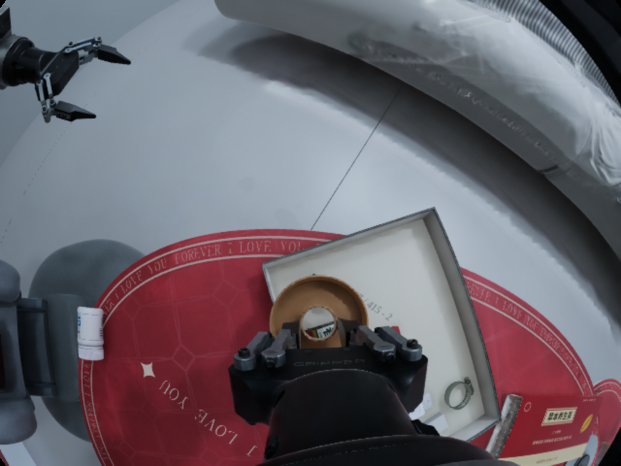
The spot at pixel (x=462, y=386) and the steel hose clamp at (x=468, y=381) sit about 1.3 centimeters from each other.
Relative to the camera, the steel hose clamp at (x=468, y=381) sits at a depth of 25.0 centimeters.
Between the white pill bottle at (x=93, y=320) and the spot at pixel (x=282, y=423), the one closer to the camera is the spot at pixel (x=282, y=423).
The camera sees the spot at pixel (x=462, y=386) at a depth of 25.6 centimeters.
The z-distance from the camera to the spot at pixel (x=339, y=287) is 23.5 centimeters.
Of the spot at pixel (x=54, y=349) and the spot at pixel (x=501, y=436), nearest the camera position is the spot at pixel (x=501, y=436).
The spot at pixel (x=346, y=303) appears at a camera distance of 23.1 centimeters.
